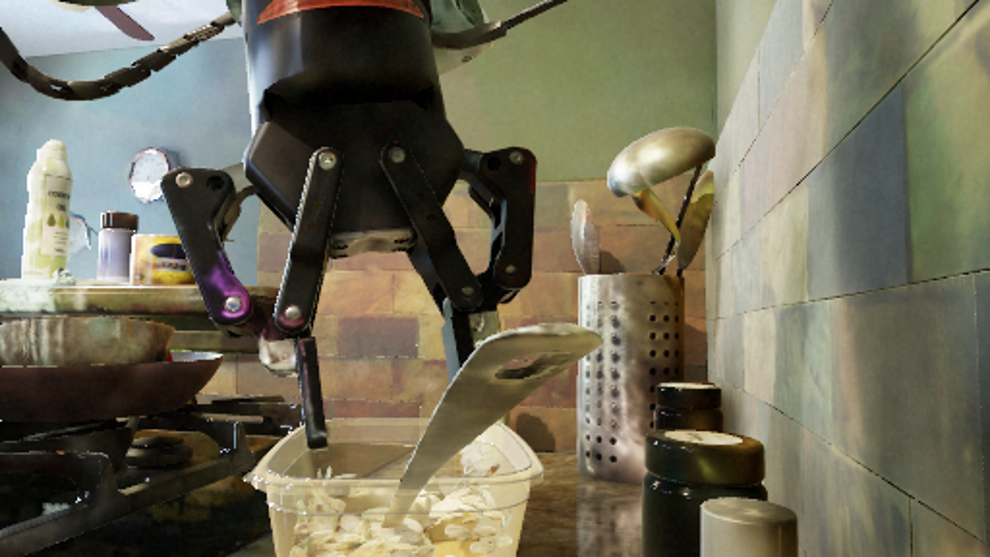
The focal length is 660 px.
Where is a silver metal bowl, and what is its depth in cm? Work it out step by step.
Position in the image: (37, 345)
Edges: (87, 315), (87, 365)
Apparent size = 365 − 315 = 50 px
Physical size ≈ 3.5 cm
Distance from the camera = focal length × physical size ÷ apparent size = 660 × 3.5 ÷ 50 = 46.2 cm
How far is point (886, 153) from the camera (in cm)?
16.8
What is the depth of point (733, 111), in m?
0.449
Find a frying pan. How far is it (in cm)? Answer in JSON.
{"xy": [138, 387], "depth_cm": 48.8}
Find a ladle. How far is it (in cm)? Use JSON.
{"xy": [642, 167], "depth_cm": 48.7}
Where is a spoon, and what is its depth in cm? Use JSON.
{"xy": [586, 231], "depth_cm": 63.0}
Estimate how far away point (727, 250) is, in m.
0.485
